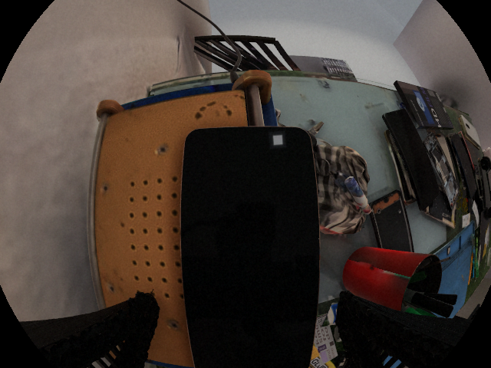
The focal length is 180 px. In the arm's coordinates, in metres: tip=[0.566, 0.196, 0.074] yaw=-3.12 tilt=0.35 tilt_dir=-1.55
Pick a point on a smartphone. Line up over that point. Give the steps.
Smartphone: at (244, 305)
Going straight down, the gripper lands at: (246, 303)
Error right in the picture ≈ -0.001 m
Error up in the picture ≈ -0.001 m
Picture right, in the arm's axes = (cos(yaw), sin(yaw)) = (cos(-3.12), sin(-3.12)) = (-1.000, -0.022)
Picture up, in the arm's axes = (-sin(yaw), cos(yaw)) = (0.022, -1.000)
Move = error right × picture right + error up × picture up = -0.001 × (-1.000, -0.022) + (-0.001) × (0.022, -1.000) = (0.001, 0.001) m
New position = tip + move = (0.566, 0.196) + (0.001, 0.001) = (0.567, 0.197) m
Distance to move = √(0.001² + 0.001²) = 0.001 m
Already lined up (within 0.02 m)? 0.001 < 0.02, so yes
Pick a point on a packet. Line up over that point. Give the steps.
Packet: at (321, 332)
Going straight down, the gripper lands at: (246, 303)
Error right in the picture ≈ 0.102 m
Error up in the picture ≈ -0.114 m
Picture right, in the arm's axes = (cos(yaw), sin(yaw)) = (cos(-3.12), sin(-3.12)) = (-1.000, -0.022)
Picture up, in the arm's axes = (-sin(yaw), cos(yaw)) = (0.022, -1.000)
Move = error right × picture right + error up × picture up = 0.102 × (-1.000, -0.022) + (-0.114) × (0.022, -1.000) = (-0.105, 0.112) m
New position = tip + move = (0.566, 0.196) + (-0.105, 0.112) = (0.461, 0.308) m
Distance to move = √((-0.105)² + 0.112²) = 0.154 m
Already lined up (within 0.02 m)? 0.154 ≥ 0.02, so no
